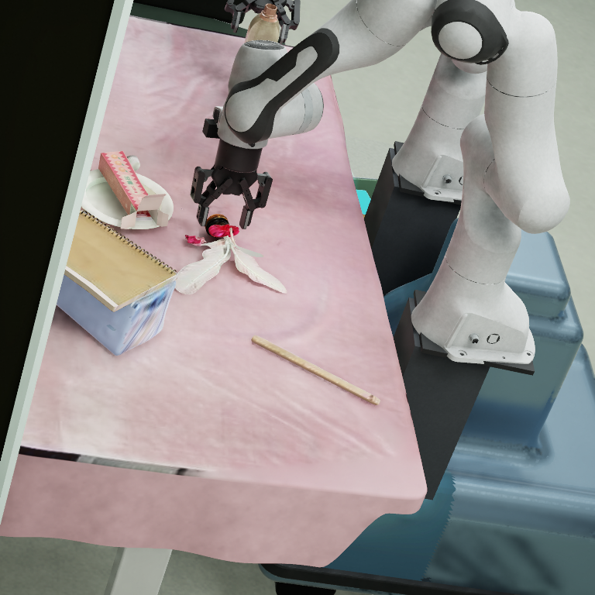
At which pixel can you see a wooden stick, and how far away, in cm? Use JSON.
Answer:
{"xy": [321, 372], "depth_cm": 309.0}

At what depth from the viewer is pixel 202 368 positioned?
3.029 m

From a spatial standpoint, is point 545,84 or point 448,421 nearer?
point 545,84

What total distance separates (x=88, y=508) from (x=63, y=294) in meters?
0.382

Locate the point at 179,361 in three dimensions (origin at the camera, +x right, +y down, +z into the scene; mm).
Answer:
(-189, 102, 3026)

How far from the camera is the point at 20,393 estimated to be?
7.982ft

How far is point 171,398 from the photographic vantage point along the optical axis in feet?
9.669

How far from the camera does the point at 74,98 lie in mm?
2189

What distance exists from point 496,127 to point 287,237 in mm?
539

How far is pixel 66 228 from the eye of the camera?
7.477ft

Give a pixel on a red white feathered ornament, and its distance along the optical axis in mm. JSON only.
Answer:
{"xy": [220, 252], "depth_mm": 3264}

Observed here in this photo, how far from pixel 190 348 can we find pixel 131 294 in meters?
0.159

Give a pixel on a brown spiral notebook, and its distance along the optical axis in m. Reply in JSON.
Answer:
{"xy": [110, 259], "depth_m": 3.018}

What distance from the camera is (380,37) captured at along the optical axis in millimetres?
2946

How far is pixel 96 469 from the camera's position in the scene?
109.84 inches

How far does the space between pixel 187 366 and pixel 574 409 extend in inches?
43.55

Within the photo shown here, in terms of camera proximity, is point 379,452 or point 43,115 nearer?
point 43,115

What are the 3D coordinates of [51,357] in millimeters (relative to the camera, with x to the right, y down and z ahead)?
(-382, 93, 2946)

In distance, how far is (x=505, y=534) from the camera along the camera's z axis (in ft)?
11.648
